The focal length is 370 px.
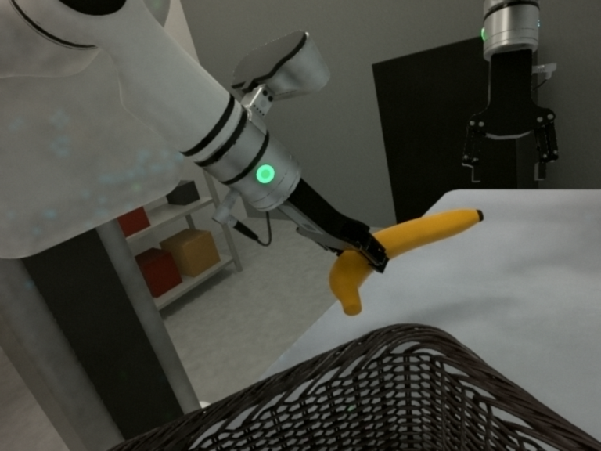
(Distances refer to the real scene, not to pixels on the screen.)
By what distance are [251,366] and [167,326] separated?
27.37 inches

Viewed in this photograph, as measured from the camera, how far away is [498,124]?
0.434 m

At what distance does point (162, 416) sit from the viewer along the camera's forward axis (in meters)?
0.581

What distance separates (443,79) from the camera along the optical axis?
1428 millimetres

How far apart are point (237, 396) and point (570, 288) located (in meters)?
0.408

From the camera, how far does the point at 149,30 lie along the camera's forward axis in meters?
0.218

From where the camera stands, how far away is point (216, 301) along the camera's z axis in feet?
7.102

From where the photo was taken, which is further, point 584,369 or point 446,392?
point 584,369

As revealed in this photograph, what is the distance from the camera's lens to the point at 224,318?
197.2cm

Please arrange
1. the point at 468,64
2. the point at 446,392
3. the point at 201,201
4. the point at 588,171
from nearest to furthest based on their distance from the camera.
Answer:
the point at 446,392, the point at 468,64, the point at 588,171, the point at 201,201

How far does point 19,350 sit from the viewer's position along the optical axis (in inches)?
18.11

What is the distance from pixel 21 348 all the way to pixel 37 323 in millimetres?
38

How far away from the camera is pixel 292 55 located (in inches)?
10.90

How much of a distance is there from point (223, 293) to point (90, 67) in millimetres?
2015

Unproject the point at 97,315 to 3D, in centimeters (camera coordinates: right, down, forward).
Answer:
(-27.4, 12.1, 49.7)

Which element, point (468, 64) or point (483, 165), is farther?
point (483, 165)

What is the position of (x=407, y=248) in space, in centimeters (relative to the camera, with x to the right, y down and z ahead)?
(11.9, 2.6, 40.8)
